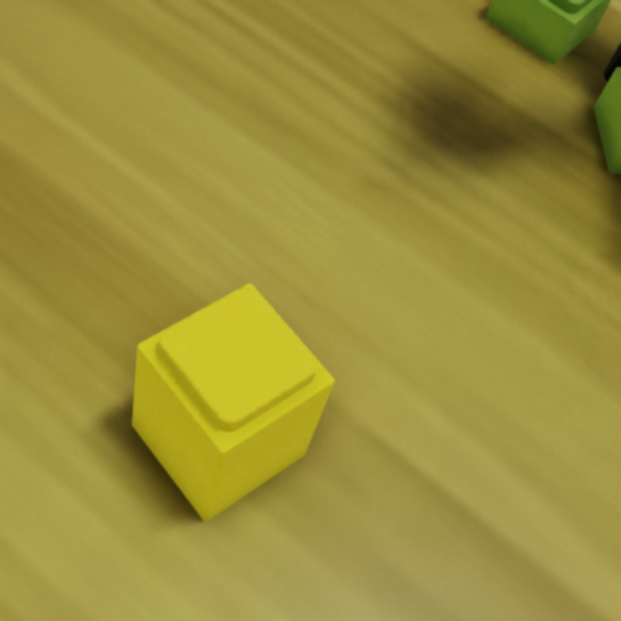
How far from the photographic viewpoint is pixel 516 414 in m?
0.26

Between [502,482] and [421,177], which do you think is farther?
[421,177]

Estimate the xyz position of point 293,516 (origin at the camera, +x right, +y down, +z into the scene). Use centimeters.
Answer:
(-0.4, 5.0, 23.5)

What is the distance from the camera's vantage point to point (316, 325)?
26.8 cm

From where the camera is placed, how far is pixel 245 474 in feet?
0.73

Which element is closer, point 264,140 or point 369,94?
point 264,140

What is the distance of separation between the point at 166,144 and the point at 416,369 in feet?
0.34

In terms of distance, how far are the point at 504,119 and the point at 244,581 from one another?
18.5 centimetres

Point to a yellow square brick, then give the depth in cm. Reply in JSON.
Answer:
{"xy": [243, 365], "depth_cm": 20.6}

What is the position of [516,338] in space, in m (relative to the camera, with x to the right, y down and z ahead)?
(0.060, 0.008, 0.278)

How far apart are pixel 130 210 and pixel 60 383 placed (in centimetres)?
6.0

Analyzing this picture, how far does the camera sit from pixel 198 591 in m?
0.22

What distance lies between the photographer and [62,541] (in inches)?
8.73

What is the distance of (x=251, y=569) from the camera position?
226 millimetres

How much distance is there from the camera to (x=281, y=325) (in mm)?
214

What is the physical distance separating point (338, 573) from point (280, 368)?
0.185 feet

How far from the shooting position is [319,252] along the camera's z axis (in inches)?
11.12

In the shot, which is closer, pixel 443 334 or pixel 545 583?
pixel 545 583
